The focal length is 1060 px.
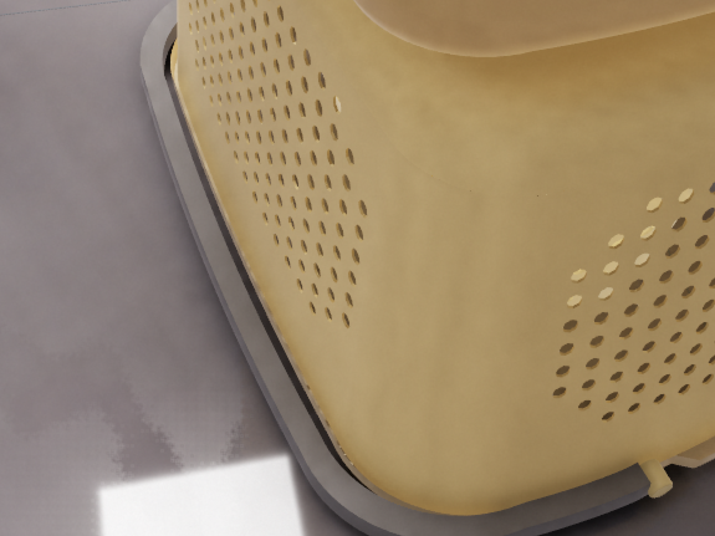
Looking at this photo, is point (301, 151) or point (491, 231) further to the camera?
point (301, 151)

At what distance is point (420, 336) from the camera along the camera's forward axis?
0.335 meters

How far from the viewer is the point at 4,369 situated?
0.441 m

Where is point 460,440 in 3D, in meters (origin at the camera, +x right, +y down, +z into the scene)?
(0.036, 0.060, 0.364)

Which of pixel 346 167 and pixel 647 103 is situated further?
pixel 346 167

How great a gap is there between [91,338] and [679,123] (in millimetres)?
268

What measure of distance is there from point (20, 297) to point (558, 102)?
10.94 inches

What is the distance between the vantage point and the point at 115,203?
498 millimetres

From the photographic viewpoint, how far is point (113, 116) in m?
0.533

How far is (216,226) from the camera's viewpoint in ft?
1.559

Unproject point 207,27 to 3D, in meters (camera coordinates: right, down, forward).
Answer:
(-0.064, -0.102, 0.450)

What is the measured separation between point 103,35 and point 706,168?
371mm

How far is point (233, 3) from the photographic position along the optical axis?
15.84 inches

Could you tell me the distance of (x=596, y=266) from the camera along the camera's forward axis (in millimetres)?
315

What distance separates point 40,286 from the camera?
468mm

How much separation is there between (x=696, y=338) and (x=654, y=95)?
11.1cm

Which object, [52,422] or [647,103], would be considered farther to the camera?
[52,422]
